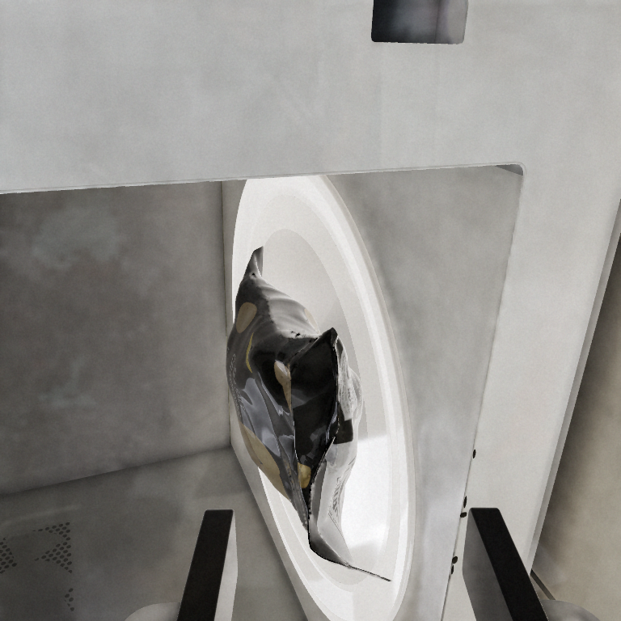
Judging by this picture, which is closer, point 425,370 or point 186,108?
point 186,108

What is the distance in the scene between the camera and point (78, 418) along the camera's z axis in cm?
51.9

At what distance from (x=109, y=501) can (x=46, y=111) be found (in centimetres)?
47.2

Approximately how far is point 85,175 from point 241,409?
0.613ft

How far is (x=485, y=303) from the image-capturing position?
182 mm

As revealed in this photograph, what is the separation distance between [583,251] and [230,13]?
0.12 metres

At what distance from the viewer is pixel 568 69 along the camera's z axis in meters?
0.15

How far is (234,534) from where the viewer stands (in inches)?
5.78

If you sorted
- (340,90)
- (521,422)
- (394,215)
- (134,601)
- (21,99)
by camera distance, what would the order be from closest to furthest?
1. (21,99)
2. (340,90)
3. (521,422)
4. (394,215)
5. (134,601)

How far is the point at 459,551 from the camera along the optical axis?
0.718 ft

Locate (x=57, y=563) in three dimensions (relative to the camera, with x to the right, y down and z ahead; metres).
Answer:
(-0.195, 0.194, 0.459)

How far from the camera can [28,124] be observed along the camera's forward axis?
0.11 m

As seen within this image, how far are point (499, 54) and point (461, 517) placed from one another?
151 millimetres

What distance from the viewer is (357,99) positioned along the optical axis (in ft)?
0.44

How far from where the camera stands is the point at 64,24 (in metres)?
0.11

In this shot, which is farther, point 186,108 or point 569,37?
point 569,37

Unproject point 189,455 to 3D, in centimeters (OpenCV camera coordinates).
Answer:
(-11.7, 14.0, 57.7)

